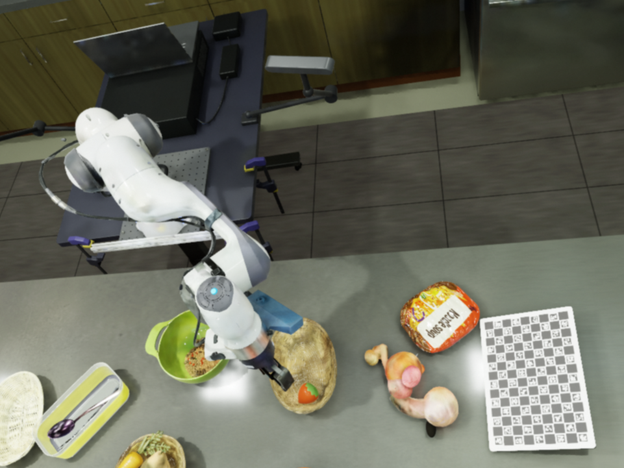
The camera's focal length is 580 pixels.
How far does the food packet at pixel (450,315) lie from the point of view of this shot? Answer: Close to 1.37 metres.
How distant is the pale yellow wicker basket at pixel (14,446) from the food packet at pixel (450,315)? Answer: Best guess: 1.13 metres.
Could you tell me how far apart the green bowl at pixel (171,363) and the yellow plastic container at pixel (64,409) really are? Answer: I'd say 0.29 metres.
